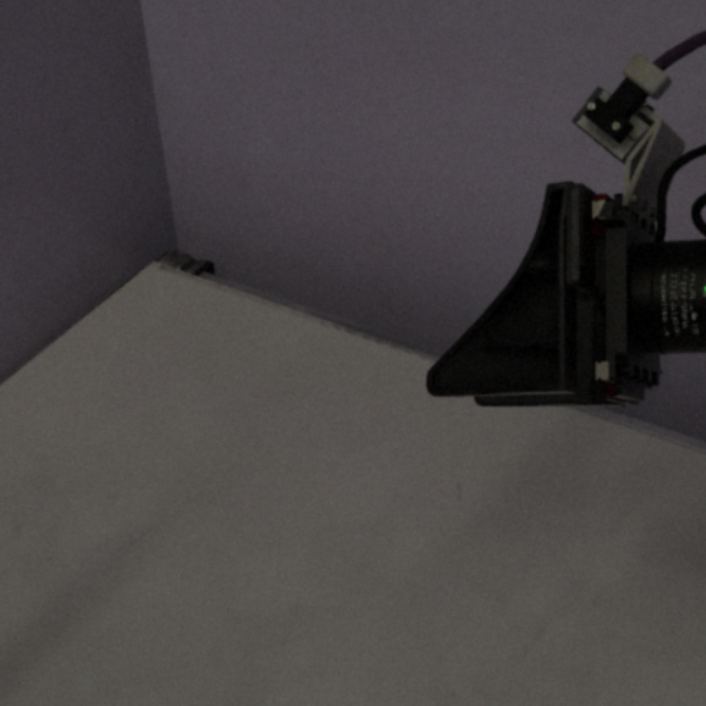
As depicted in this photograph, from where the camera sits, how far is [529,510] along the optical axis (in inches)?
46.61

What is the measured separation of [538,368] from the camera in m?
0.851

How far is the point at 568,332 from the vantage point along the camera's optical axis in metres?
0.831

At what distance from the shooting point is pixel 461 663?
107.7cm

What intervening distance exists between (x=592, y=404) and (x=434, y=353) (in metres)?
0.435

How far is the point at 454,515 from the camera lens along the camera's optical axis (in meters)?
1.185

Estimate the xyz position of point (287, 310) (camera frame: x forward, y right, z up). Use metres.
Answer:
(1.389, -0.052, 0.034)

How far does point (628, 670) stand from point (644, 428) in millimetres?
249

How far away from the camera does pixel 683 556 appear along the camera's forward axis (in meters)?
1.138

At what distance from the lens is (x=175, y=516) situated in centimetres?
120.3

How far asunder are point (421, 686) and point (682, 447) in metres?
0.285

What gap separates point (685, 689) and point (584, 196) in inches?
14.15

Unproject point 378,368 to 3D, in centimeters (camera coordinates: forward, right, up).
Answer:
(132.2, 1.9, -1.2)

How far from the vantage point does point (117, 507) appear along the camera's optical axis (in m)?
1.214

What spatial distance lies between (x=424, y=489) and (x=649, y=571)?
17.1 centimetres

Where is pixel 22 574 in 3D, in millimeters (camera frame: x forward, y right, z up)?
(1168, -219, -147)

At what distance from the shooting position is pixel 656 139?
34.02 inches

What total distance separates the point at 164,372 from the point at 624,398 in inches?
20.49
